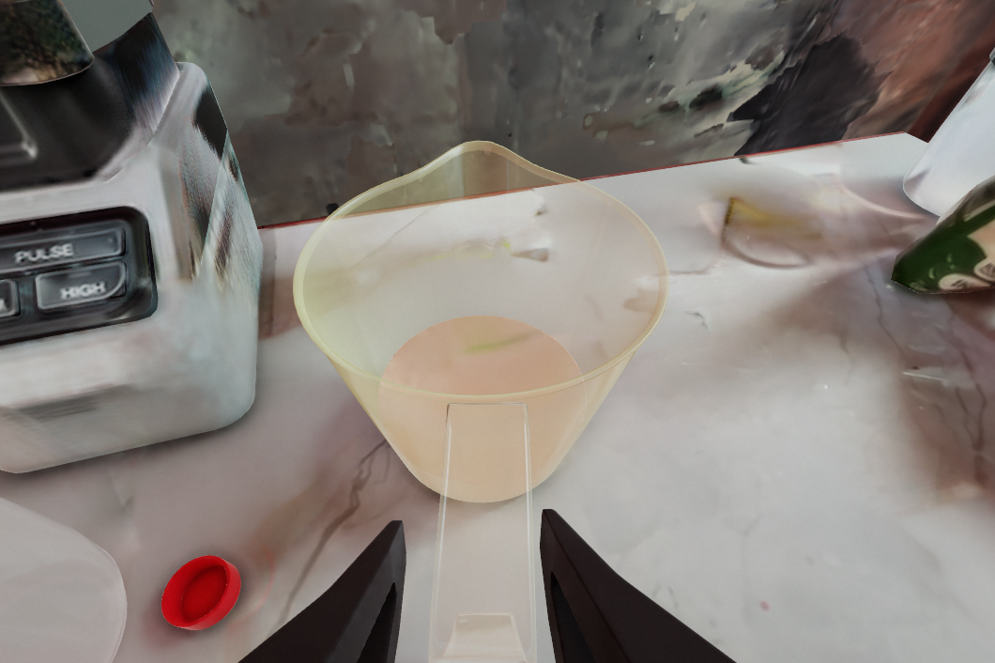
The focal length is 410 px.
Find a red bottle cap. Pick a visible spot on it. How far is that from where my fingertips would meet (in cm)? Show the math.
Where the fingertips would meet: at (472, 533), depth: about 11.1 cm
Red bottle cap: at (197, 597), depth: about 20.3 cm
Forward = object depth - fingertip depth = 20.3 - 11.1 = 9.2 cm
Right of the fingertips: about -13.5 cm
Down from the fingertips: about 6.6 cm
Total distance = sqrt(forward^2 + right^2 + down^2) = sqrt(9.2^2 + (-13.5)^2 + 6.6^2) = 17.6 cm
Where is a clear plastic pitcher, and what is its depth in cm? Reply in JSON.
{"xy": [422, 302], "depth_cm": 24.8}
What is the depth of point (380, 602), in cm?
8.4
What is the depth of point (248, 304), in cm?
29.9
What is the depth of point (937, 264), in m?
0.310
